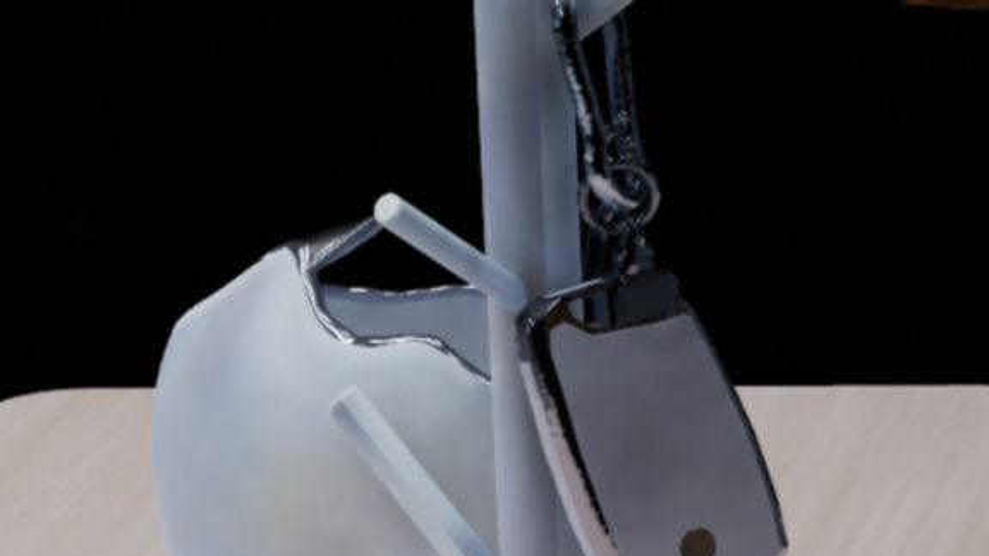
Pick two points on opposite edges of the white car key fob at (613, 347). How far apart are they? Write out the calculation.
Actual span ~ 3.8 cm
Edge pixels: (521, 375), (701, 322)
Span in pixels = sqrt((701 - 521)**2 + (375 - 322)**2) = 188 px
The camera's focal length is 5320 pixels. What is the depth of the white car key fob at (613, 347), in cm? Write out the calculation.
Depth = focal length * actual span / span in pixels = 5320 * 3.8 / 188 = 107.5 cm
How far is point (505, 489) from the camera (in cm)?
107.2
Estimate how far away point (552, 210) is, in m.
1.051
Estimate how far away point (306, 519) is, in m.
1.171
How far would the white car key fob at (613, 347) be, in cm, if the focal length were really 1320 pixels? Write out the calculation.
Depth = focal length * actual span / span in pixels = 1320 * 3.8 / 188 = 26.7 cm
